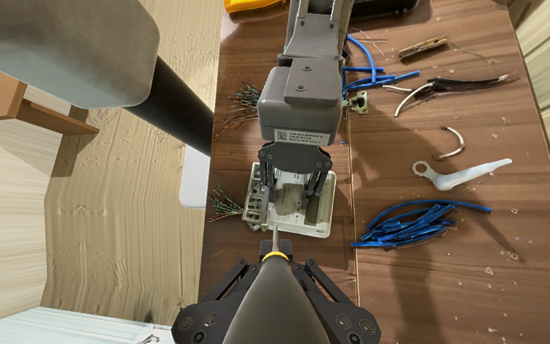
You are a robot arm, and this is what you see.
Input: Of pixel (495, 282) and the blue sleeves near (417, 72), which is a longer way from the camera? Use a full sentence.
Output: In terms of distance to the camera, between pixel (495, 282) and the blue sleeves near (417, 72) the larger belongs to the blue sleeves near (417, 72).
Input: distance camera the white nozzle near (441, 185)
Use a full sentence.
Output: The estimated depth of the white nozzle near (441, 185) from the camera is 27.7 cm.
Input: Now find how far the white nozzle near (441, 185) is from the loose wire strands near (233, 211). Use a full sentence.
Output: From the loose wire strands near (233, 211) to the white nozzle near (441, 185) it is 31.3 cm.
Input: Is the blue sleeve near (406, 242) more than 40 cm from where the picture was taken?
Output: Nope
Input: Which has the larger depth value, pixel (156, 265) or pixel (61, 40)? Use a full sentence.
Output: In terms of distance to the camera, between pixel (156, 265) and pixel (61, 40) the larger belongs to pixel (156, 265).
